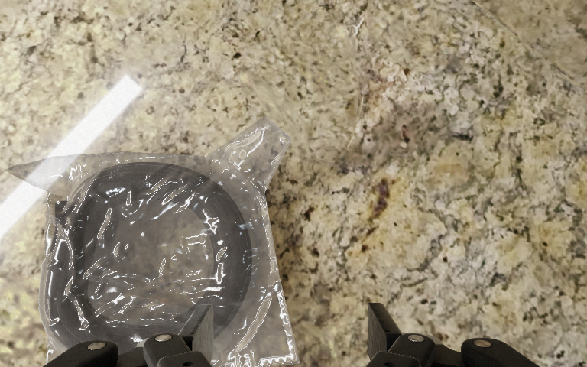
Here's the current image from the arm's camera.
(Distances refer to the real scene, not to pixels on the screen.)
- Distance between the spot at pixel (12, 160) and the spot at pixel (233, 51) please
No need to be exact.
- 19 cm.
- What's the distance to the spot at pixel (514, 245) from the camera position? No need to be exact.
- 32 cm.
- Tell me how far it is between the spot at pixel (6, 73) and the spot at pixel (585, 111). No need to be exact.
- 45 cm.
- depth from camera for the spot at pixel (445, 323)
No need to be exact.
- 31 cm.
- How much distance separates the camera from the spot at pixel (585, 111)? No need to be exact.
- 34 cm.
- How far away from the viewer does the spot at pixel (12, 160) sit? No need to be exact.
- 33 cm.
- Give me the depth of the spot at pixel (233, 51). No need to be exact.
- 34 cm.
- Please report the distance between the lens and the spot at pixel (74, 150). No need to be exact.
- 33 cm.
